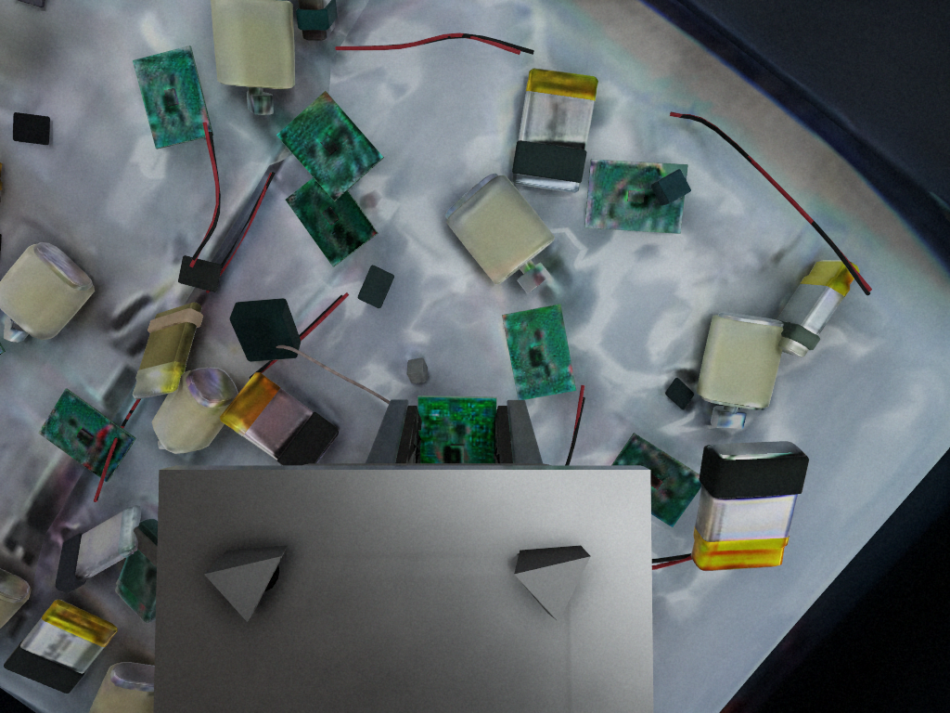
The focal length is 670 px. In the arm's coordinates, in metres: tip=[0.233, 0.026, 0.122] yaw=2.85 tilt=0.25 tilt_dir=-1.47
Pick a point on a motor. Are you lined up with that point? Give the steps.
Motor: pixel (742, 382)
Spot straight below the gripper: (478, 401)
Gap right in the picture ≈ 0.074 m
Gap up in the picture ≈ 0.009 m
Picture right, in the arm's axes = (cos(yaw), sin(yaw)) = (cos(2.85), sin(2.85)) = (-0.958, 0.287)
Picture up, in the arm's axes = (-sin(yaw), cos(yaw)) = (-0.287, -0.958)
Move = gap right * picture right + gap up * picture up = 0.074 * (-0.958, 0.287) + 0.009 * (-0.287, -0.958) = (-0.073, 0.013) m
Target = tip + move = (0.233, 0.026) + (-0.073, 0.013) = (0.160, 0.039) m
Length of the move = sqrt((-0.073)^2 + 0.013^2) = 0.074 m
Lined up (within 0.02 m)? 0.074 >= 0.02, so no
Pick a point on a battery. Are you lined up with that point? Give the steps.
Battery: pixel (166, 325)
Spot straight below the gripper: (478, 401)
Gap right in the picture ≈ -0.091 m
Gap up in the picture ≈ 0.023 m
Picture right, in the arm's axes = (cos(yaw), sin(yaw)) = (cos(2.85), sin(2.85)) = (-0.958, 0.287)
Picture up, in the arm's axes = (-sin(yaw), cos(yaw)) = (-0.287, -0.958)
Move = gap right * picture right + gap up * picture up = -0.091 * (-0.958, 0.287) + 0.023 * (-0.287, -0.958) = (0.081, -0.048) m
Target = tip + move = (0.233, 0.026) + (0.081, -0.048) = (0.314, -0.022) m
Length of the move = sqrt(0.081^2 + (-0.048)^2) = 0.094 m
Lined up (within 0.02 m)? 0.094 >= 0.02, so no
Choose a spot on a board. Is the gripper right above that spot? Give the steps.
Board: pixel (612, 192)
Spot straight below the gripper: (478, 401)
Gap right in the picture ≈ 0.037 m
Gap up in the picture ≈ 0.060 m
Picture right, in the arm's axes = (cos(yaw), sin(yaw)) = (cos(2.85), sin(2.85)) = (-0.958, 0.287)
Picture up, in the arm's axes = (-sin(yaw), cos(yaw)) = (-0.287, -0.958)
Move = gap right * picture right + gap up * picture up = 0.037 * (-0.958, 0.287) + 0.060 * (-0.287, -0.958) = (-0.053, -0.047) m
Target = tip + move = (0.233, 0.026) + (-0.053, -0.047) = (0.180, -0.021) m
Length of the move = sqrt((-0.053)^2 + (-0.047)^2) = 0.071 m
Lined up (within 0.02 m)? 0.071 >= 0.02, so no
